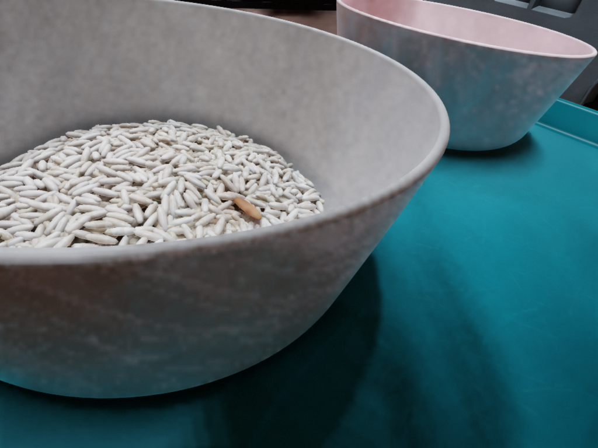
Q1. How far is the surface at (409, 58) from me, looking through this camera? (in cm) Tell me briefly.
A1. About 14.6 cm from the camera.

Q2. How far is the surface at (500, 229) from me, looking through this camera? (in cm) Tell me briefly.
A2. About 13.0 cm from the camera.

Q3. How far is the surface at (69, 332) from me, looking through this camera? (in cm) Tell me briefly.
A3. About 4.0 cm from the camera.

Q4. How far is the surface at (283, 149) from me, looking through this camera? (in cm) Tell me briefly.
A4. About 13.1 cm from the camera.

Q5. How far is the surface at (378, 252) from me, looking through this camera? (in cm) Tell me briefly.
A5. About 11.1 cm from the camera.

